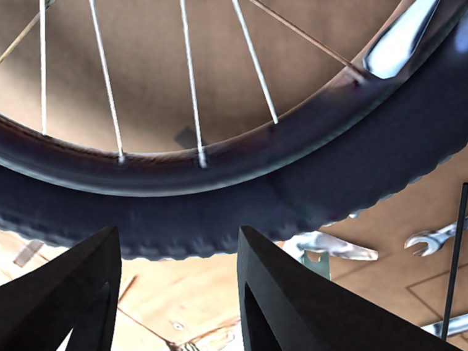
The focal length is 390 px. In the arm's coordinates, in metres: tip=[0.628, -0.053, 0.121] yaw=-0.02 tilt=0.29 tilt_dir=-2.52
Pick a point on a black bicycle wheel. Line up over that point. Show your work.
Black bicycle wheel: at (327, 182)
Going straight down, the gripper lands at: (255, 30)
Gap right in the image ≈ 0.050 m
Gap up in the image ≈ -0.049 m
Image right, in the arm's axes = (cos(yaw), sin(yaw)) = (cos(-0.02), sin(-0.02)) = (1.000, -0.020)
Image up, in the arm's axes = (-sin(yaw), cos(yaw)) = (0.020, 1.000)
Move = gap right · image right + gap up · image up = 0.050 · (1.000, -0.020) + (-0.049) · (0.020, 1.000) = (0.049, -0.050) m
Goal = tip + move = (0.628, -0.053) + (0.049, -0.050) = (0.677, -0.103) m
Length of the move = √(0.049² + (-0.050)²) = 0.070 m
Lined up to begin with (within 0.02 m)? 0.070 ≥ 0.02, so no
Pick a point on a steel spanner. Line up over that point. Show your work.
Steel spanner: at (431, 236)
Going straight down, the gripper lands at: (255, 30)
Gap right in the image ≈ 0.149 m
Gap up in the image ≈ -0.144 m
Image right, in the arm's axes = (cos(yaw), sin(yaw)) = (cos(-0.02), sin(-0.02)) = (1.000, -0.020)
Image up, in the arm's axes = (-sin(yaw), cos(yaw)) = (0.020, 1.000)
Move = gap right · image right + gap up · image up = 0.149 · (1.000, -0.020) + (-0.144) · (0.020, 1.000) = (0.146, -0.147) m
Goal = tip + move = (0.628, -0.053) + (0.146, -0.147) = (0.774, -0.200) m
Length of the move = √(0.146² + (-0.147)²) = 0.207 m
Lined up to begin with (within 0.02 m)? 0.207 ≥ 0.02, so no
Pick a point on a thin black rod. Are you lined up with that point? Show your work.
Thin black rod: at (463, 202)
Going straight down, the gripper lands at: (255, 30)
Gap right in the image ≈ 0.156 m
Gap up in the image ≈ -0.106 m
Image right, in the arm's axes = (cos(yaw), sin(yaw)) = (cos(-0.02), sin(-0.02)) = (1.000, -0.020)
Image up, in the arm's axes = (-sin(yaw), cos(yaw)) = (0.020, 1.000)
Move = gap right · image right + gap up · image up = 0.156 · (1.000, -0.020) + (-0.106) · (0.020, 1.000) = (0.154, -0.109) m
Goal = tip + move = (0.628, -0.053) + (0.154, -0.109) = (0.782, -0.162) m
Length of the move = √(0.154² + (-0.109)²) = 0.189 m
Lined up (within 0.02 m)? 0.189 ≥ 0.02, so no
